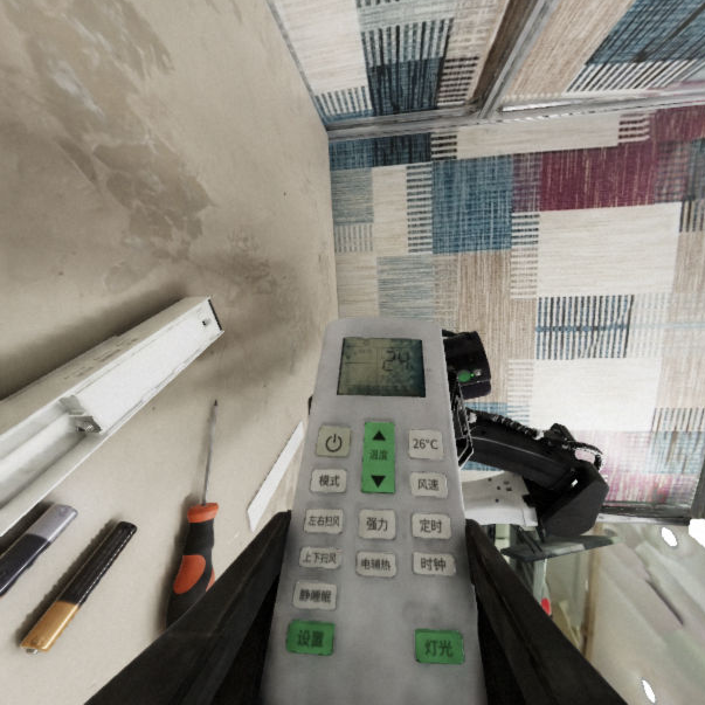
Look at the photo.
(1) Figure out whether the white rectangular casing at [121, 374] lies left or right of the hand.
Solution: Pretty sure it's left.
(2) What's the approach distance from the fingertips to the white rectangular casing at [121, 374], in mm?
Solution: The white rectangular casing at [121, 374]: 46 millimeters.
